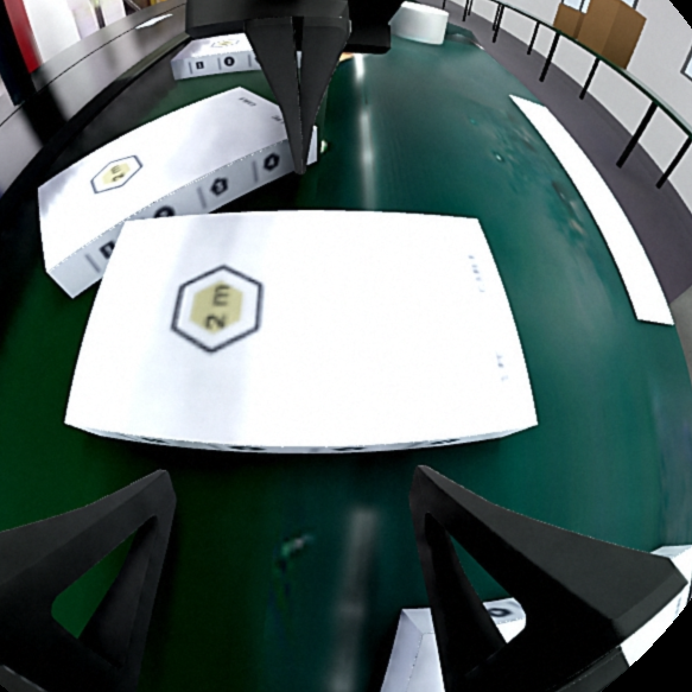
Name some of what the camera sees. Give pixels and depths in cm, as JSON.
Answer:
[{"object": "white roll", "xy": [429, 25], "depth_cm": 37.1}, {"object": "white box", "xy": [323, 355], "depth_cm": 12.2}]

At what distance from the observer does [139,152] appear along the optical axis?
166 millimetres

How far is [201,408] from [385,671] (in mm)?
142

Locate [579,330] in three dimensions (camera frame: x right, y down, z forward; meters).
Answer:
(0.150, -0.006, 0.176)

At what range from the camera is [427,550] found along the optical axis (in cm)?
7.8

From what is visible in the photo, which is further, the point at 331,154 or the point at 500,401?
the point at 331,154

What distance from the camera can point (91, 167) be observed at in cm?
15.9

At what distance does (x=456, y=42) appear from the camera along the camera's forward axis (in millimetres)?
452

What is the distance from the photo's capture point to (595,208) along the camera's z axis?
0.233 m

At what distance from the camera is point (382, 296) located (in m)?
0.135

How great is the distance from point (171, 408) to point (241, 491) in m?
0.048

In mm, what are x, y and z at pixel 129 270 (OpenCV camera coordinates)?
(-100, -34, 127)

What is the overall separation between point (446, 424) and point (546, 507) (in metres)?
0.085

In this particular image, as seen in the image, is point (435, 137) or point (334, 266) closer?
point (334, 266)

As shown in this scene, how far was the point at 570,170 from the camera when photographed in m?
0.255

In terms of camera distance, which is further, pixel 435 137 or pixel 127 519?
pixel 435 137

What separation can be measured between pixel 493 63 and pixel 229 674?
79.7cm

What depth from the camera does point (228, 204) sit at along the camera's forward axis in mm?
189
